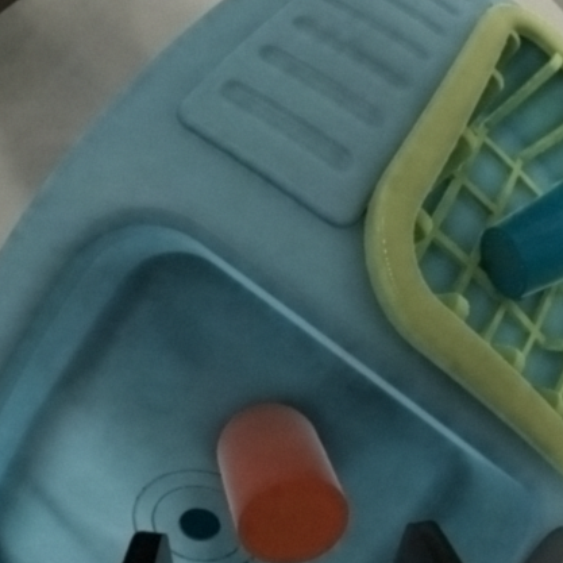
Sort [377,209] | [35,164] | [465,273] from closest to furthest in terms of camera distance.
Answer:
[377,209]
[465,273]
[35,164]

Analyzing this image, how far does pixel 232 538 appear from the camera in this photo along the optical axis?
0.130 meters

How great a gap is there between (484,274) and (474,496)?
96 millimetres

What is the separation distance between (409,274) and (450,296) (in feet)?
0.064

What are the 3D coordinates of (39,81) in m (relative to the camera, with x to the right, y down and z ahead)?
(-0.155, -0.135, 0.175)

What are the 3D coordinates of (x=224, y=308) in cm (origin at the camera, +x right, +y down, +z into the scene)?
(-2.1, 1.0, 13.5)

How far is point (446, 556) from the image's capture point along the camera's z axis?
0.054 metres

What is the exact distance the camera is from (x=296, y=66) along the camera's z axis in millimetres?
84

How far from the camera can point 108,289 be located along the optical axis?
0.375ft

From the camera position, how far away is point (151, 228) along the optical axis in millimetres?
86

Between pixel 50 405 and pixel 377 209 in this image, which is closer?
pixel 377 209

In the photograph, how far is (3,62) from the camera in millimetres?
173

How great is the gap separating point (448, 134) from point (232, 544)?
0.565ft

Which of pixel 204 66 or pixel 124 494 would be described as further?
pixel 124 494

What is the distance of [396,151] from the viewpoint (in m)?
0.083

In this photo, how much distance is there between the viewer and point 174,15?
18.8 cm

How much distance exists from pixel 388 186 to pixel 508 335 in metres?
0.118

